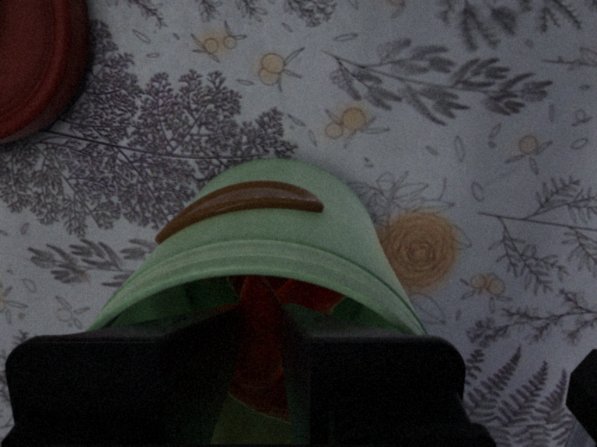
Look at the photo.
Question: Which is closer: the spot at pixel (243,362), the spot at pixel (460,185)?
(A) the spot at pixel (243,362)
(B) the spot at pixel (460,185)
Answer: (A) the spot at pixel (243,362)

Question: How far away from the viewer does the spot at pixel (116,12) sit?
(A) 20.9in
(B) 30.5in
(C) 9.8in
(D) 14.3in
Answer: (C) 9.8in

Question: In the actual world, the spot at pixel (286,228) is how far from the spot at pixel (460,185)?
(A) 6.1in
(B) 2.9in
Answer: (A) 6.1in

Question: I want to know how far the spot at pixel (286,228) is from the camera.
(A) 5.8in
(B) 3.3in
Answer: (A) 5.8in

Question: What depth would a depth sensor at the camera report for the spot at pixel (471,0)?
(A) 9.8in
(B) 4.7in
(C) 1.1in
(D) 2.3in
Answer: (A) 9.8in

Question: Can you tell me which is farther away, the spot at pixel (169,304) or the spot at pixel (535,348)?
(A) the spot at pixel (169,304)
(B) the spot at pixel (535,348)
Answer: (B) the spot at pixel (535,348)

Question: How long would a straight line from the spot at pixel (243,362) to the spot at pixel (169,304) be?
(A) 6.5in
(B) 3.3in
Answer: (B) 3.3in

